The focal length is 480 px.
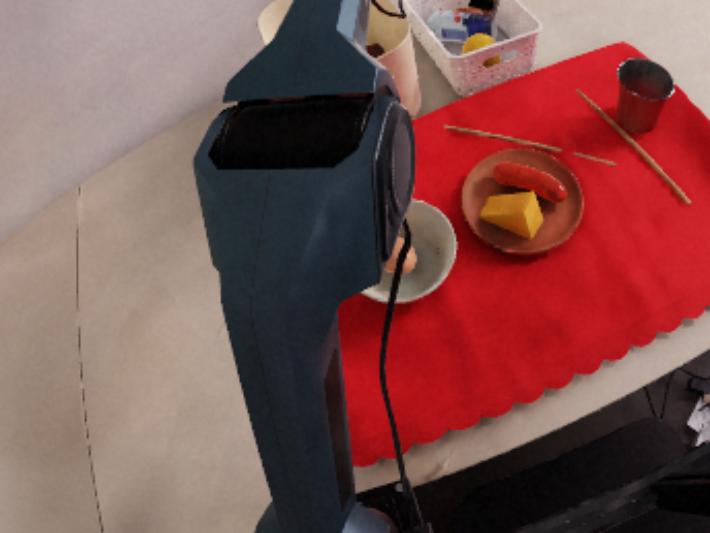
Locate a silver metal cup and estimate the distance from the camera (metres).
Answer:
[642,89], 0.553 metres

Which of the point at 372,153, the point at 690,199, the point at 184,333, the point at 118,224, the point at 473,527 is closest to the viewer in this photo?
the point at 372,153

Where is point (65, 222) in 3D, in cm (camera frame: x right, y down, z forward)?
(-55.9, -9.3, 81.7)

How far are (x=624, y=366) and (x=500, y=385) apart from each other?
5.55 inches

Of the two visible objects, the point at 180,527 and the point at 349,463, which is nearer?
the point at 349,463

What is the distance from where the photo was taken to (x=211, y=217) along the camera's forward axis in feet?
0.73

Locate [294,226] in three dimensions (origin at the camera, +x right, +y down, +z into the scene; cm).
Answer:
(-2.5, -1.6, 19.5)

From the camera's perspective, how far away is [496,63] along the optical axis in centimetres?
63.8

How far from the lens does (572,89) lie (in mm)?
610

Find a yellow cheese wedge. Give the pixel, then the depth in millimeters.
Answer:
(521, 211), 508 millimeters

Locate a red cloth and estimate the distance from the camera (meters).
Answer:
(500, 360), 0.493 meters

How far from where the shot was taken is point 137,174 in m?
0.80

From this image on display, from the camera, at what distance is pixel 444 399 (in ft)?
1.61

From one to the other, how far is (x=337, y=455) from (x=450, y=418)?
0.830 ft

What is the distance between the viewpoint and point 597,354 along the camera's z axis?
0.47 metres

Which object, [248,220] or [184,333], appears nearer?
[248,220]

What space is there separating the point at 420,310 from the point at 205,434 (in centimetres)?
30.5

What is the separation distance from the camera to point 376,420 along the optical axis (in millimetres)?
500

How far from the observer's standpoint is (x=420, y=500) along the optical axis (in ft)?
3.69

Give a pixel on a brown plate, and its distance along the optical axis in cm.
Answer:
[564, 215], 53.7 cm

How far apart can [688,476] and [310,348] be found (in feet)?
1.28
